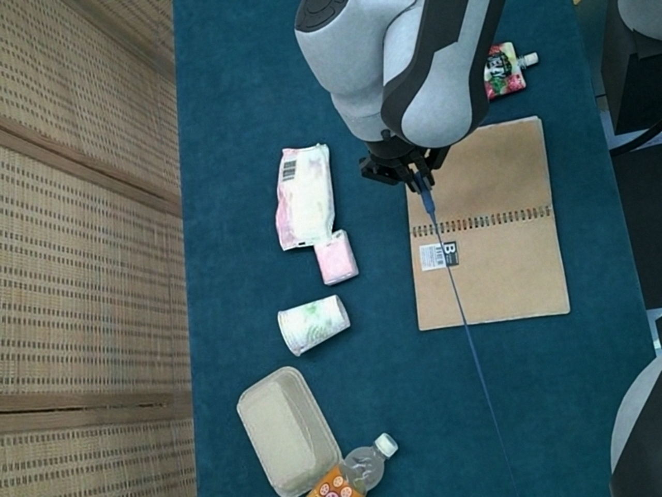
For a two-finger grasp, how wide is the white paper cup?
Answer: Measured across, the white paper cup comes to 6.2 cm.
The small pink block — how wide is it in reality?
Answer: Edge to edge, the small pink block spans 5.6 cm.
